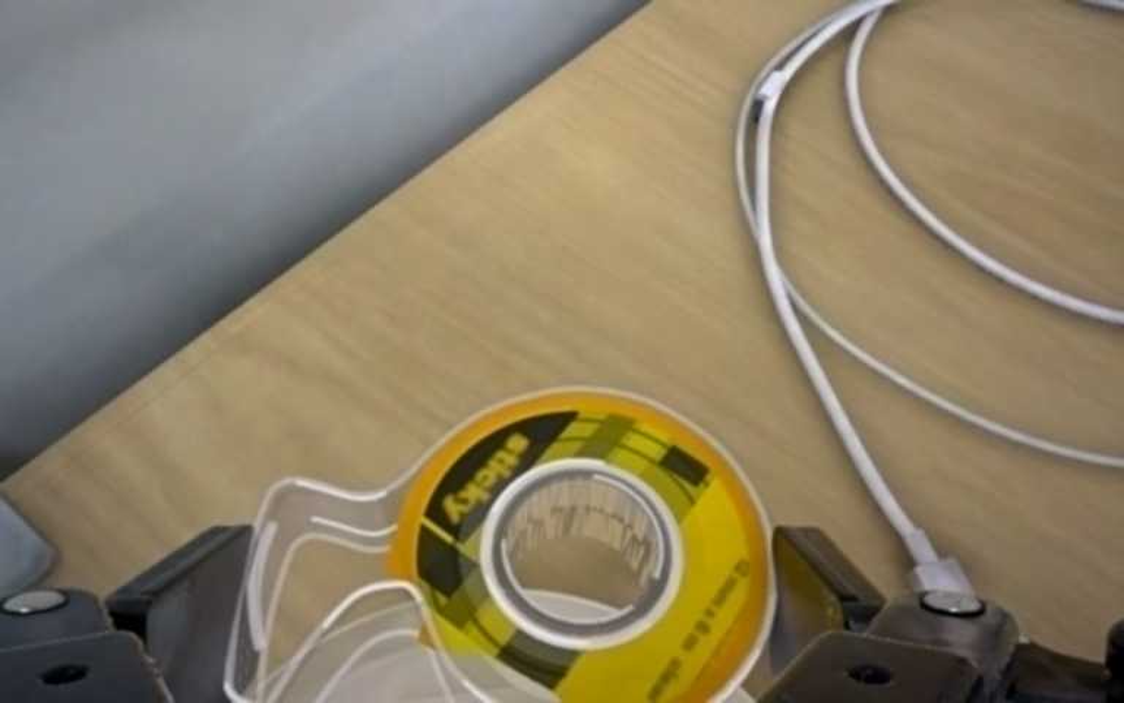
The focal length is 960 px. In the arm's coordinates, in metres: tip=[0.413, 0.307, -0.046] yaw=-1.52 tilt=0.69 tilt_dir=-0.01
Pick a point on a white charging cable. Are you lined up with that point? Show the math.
White charging cable: pixel (994, 429)
Where the gripper would land if lowered vertically: (514, 689)
Gap right in the picture ≈ 0.127 m
Gap up in the picture ≈ 0.078 m
Picture right, in the arm's axes = (cos(yaw), sin(yaw)) = (cos(-1.52), sin(-1.52)) = (0.051, -0.999)
Picture up, in the arm's axes = (-sin(yaw), cos(yaw)) = (0.999, 0.051)
Move = gap right · picture right + gap up · picture up = 0.127 · (0.051, -0.999) + 0.078 · (0.999, 0.051) = (0.084, -0.123) m
Goal = tip + move = (0.413, 0.307) + (0.084, -0.123) = (0.497, 0.184) m
Distance to move = √(0.084² + (-0.123)²) = 0.149 m
Lined up (within 0.02 m)? 0.149 ≥ 0.02, so no
